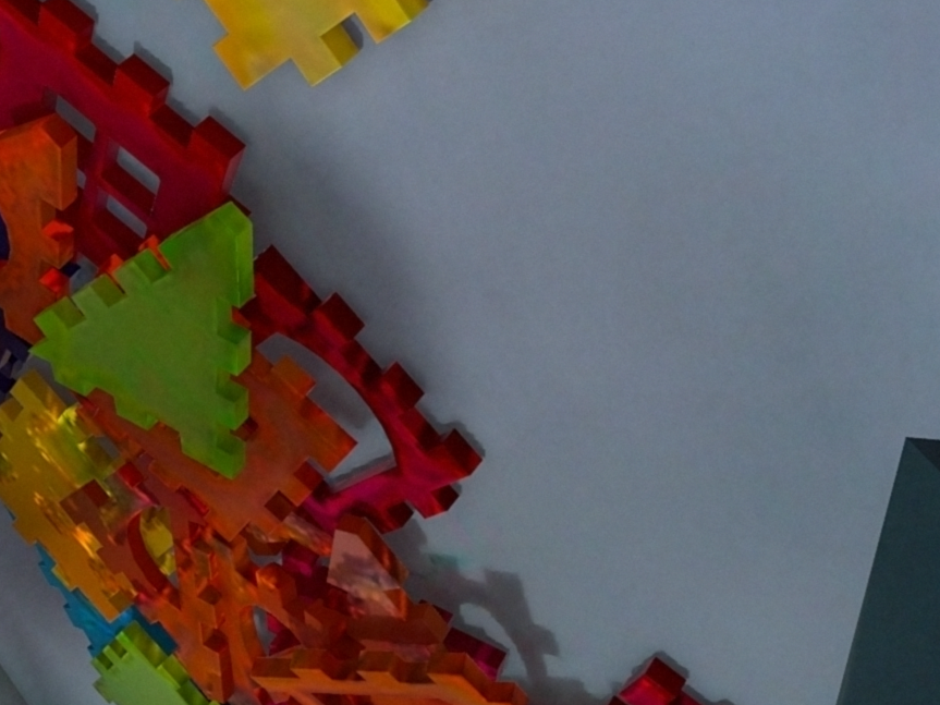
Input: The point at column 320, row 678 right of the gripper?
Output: no
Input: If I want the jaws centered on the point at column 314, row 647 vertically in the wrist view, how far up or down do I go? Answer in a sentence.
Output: Go 3.7 inches down.
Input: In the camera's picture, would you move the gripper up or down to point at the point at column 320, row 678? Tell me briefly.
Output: Down, as the camera sees it.
